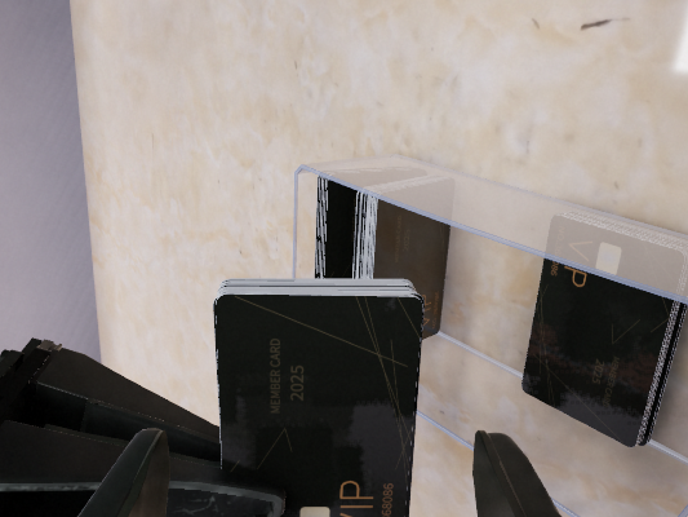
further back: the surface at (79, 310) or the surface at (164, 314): The surface at (79, 310)
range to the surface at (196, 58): 478 millimetres
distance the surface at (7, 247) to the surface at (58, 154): 125 millimetres
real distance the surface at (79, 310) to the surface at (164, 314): 281 millimetres
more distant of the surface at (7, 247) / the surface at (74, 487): The surface at (7, 247)
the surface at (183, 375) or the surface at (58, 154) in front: The surface at (183, 375)
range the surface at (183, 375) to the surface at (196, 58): 302 millimetres
